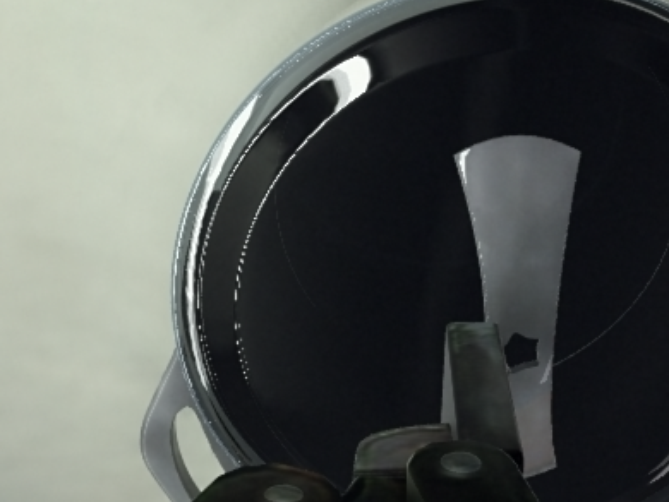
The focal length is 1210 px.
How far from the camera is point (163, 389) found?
0.739 ft

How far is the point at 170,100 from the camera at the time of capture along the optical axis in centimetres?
28.1

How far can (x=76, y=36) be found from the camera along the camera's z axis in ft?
0.907

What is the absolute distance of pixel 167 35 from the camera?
0.905ft

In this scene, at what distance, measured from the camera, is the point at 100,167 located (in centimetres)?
28.7

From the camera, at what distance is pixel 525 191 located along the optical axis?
18.6 cm

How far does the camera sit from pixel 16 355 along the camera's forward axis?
30.4cm

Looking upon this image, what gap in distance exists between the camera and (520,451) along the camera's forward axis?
133 mm

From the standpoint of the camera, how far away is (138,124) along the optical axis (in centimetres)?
28.3
